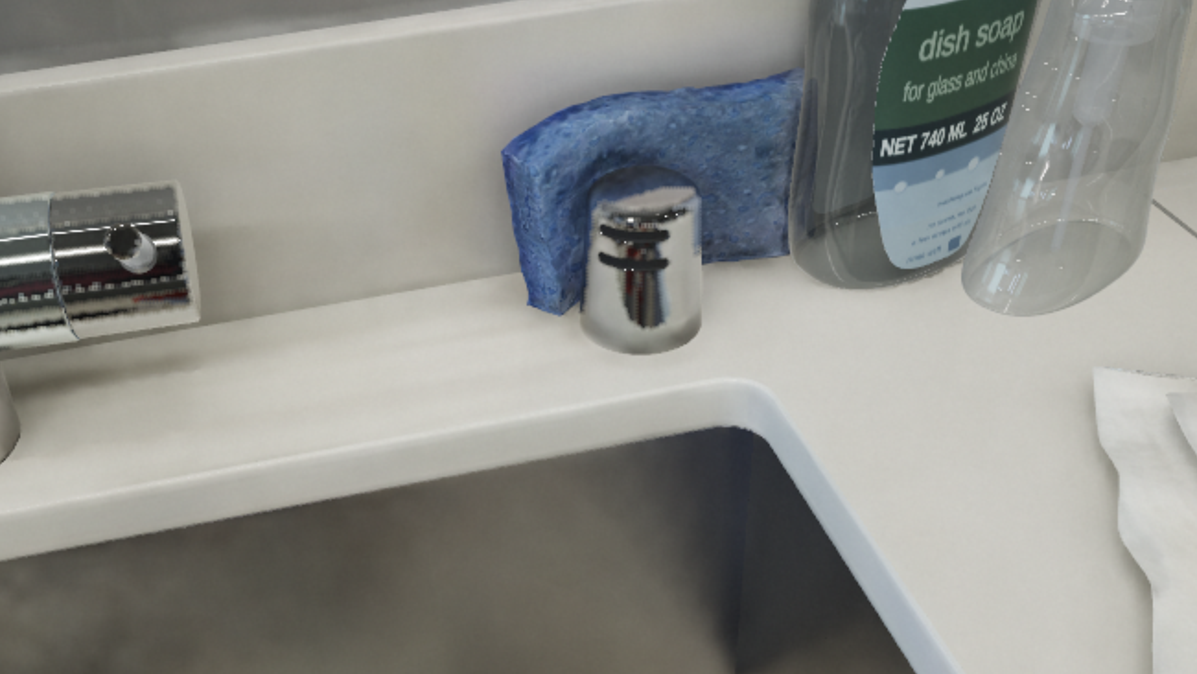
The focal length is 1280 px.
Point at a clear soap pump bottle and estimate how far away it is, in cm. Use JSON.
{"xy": [1089, 148], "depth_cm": 41.8}
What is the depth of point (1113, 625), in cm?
34.4
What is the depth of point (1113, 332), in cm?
44.4
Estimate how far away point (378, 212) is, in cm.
47.3
